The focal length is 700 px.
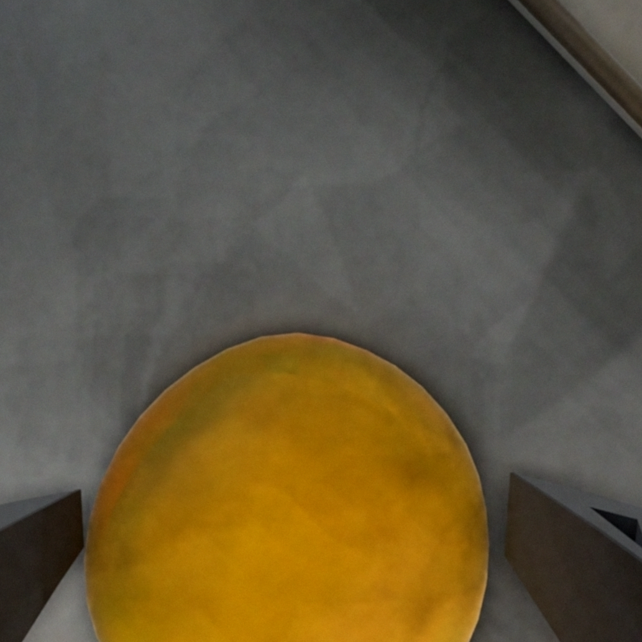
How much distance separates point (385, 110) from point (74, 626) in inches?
4.66

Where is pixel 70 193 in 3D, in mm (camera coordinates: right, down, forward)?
(-49, -25, 137)

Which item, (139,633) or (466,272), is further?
(466,272)

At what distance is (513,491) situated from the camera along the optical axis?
12.0 cm

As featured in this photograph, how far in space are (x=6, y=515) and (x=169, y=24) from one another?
96 mm

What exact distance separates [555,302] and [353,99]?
0.188 feet

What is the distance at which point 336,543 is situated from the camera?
0.102 metres

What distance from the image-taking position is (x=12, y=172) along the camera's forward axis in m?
0.136

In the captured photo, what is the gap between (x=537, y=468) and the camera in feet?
0.462

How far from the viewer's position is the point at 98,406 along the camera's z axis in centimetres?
13.7

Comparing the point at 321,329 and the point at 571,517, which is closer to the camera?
the point at 571,517

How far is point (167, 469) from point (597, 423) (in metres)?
0.086

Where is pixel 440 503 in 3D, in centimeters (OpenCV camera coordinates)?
(1.9, 2.8, 10.9)

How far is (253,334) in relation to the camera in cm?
13.8

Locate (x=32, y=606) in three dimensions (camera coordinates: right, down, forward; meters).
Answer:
(-0.043, 0.042, 0.104)

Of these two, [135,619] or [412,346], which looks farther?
[412,346]

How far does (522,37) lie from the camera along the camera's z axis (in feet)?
0.463

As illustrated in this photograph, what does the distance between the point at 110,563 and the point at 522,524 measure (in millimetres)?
66

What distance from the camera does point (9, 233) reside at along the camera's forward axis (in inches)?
5.37

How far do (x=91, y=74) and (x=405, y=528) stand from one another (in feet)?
0.340

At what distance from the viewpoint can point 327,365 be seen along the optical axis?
0.113 meters
